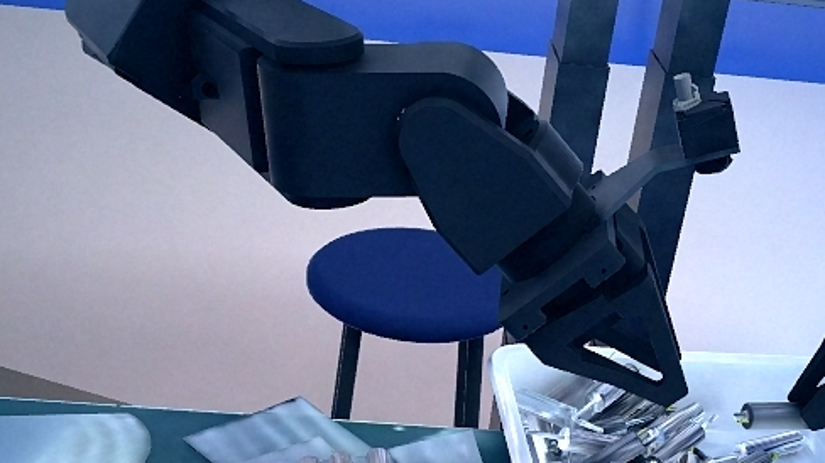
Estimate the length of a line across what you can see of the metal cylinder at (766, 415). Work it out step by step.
Real span ≈ 3.5 cm
Edges: (734, 415), (799, 415)
Span in pixels = 799 - 734 = 65 px
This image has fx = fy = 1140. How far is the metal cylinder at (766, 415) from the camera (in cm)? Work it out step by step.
Depth = focal length * real span / span in pixels = 1140 * 3.5 / 65 = 61.4 cm
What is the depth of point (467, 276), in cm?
165.1
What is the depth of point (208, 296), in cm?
245.5
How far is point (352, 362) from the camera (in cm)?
161.1
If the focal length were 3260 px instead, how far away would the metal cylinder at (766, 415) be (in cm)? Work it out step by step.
Depth = focal length * real span / span in pixels = 3260 * 3.5 / 65 = 175.5 cm
